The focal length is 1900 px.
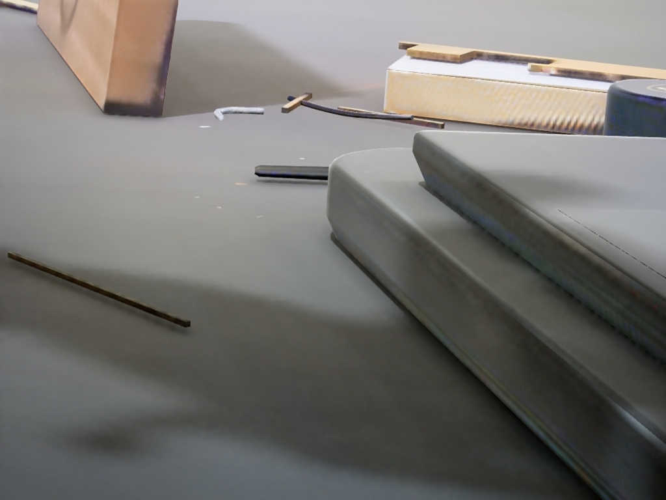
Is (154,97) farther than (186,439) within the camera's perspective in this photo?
Yes

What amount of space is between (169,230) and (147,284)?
5.9 cm

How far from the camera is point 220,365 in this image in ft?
1.232

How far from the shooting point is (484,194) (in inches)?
16.12

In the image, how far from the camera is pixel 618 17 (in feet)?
3.818

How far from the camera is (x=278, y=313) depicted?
41.8 centimetres

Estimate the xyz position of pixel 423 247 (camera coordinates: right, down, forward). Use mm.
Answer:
(19, -1, 406)

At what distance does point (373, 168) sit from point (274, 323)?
0.088 meters

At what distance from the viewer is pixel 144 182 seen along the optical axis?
55.1cm

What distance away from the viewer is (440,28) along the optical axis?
3.369 ft

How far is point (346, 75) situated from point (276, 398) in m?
0.467

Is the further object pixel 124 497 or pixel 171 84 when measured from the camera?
pixel 171 84

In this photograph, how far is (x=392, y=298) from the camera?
1.437 feet

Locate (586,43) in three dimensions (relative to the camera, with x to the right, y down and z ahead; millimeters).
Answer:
(134, -109, 1005)

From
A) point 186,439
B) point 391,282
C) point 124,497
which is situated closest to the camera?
point 124,497

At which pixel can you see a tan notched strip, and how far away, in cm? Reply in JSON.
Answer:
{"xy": [612, 75], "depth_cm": 70.9}

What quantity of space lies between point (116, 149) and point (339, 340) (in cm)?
21.8

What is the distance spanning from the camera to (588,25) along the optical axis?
1.099 meters
